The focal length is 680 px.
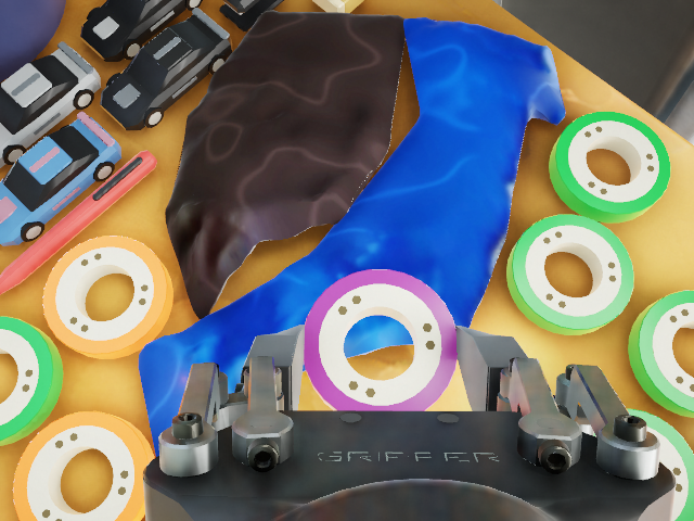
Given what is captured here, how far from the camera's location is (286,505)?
106 millimetres

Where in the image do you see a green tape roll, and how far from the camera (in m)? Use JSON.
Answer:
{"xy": [574, 229], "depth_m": 0.297}

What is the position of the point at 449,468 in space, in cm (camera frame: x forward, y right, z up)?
(11.9, 1.8, -3.7)

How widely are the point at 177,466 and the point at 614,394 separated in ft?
0.28

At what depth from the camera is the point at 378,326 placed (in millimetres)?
279

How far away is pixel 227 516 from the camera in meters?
0.11

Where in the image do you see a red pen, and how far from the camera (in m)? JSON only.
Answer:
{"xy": [116, 188], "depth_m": 0.306}

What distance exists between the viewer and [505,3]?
19.75 inches

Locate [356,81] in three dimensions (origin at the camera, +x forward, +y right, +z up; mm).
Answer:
(310, 4, 82)

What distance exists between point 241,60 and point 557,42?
247 millimetres

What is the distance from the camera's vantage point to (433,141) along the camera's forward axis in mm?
301

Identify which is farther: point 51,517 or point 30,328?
point 30,328

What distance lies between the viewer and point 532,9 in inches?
18.34

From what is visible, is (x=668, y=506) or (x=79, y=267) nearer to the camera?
(x=668, y=506)

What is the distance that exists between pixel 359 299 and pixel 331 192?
0.226 ft

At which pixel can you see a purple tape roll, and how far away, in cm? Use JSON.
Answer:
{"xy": [321, 331], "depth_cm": 22.7}

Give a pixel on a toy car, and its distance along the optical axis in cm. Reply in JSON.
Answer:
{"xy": [176, 75], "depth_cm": 31.6}

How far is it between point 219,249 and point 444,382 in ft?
0.38

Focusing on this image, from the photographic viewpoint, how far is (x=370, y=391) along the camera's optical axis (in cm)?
22.1

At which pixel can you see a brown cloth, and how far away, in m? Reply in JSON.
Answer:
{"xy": [266, 166], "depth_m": 0.292}

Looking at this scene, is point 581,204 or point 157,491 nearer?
point 157,491

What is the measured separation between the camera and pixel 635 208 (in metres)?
0.30
